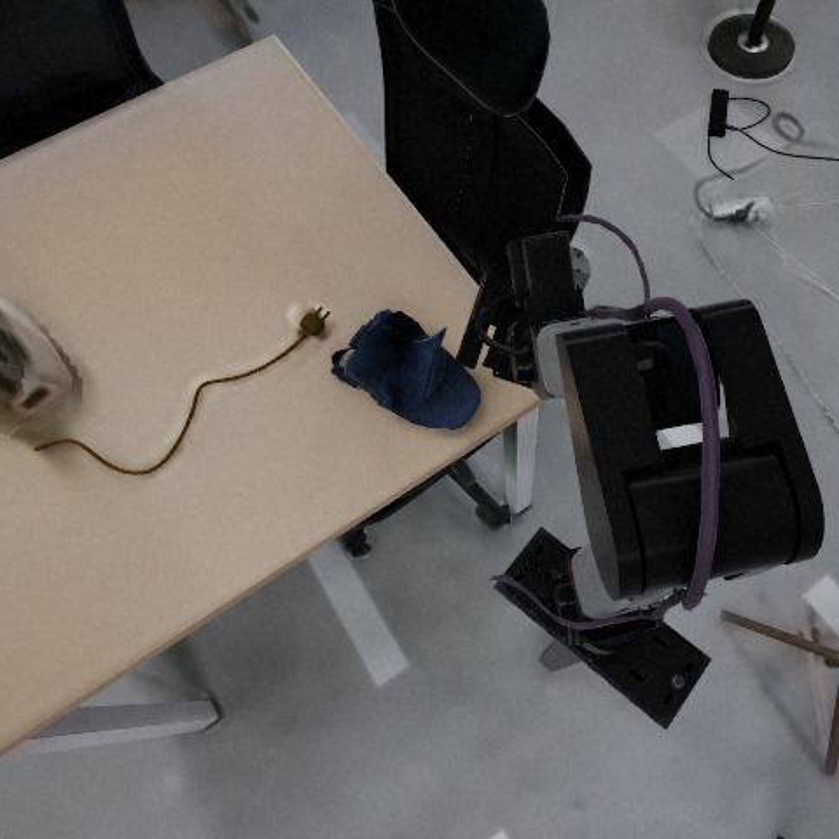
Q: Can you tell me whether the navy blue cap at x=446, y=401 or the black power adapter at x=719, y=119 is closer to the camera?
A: Going with the navy blue cap.
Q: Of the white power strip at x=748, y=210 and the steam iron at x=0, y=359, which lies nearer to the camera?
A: That's the steam iron.
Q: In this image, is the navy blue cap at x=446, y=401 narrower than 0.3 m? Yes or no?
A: Yes.
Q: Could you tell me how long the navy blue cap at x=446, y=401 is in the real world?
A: About 0.21 m.
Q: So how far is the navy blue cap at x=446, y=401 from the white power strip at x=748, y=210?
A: Close to 1.48 m.
